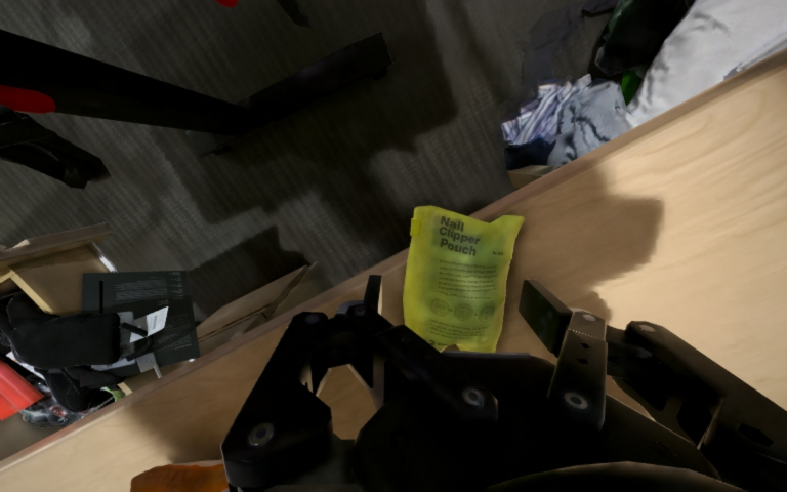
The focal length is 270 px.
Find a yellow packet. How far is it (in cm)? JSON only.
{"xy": [435, 310], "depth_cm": 16.3}
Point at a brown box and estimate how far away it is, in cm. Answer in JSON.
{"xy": [266, 298], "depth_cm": 73.7}
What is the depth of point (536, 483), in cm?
3.5
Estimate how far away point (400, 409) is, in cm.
7.1
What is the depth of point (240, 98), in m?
0.843
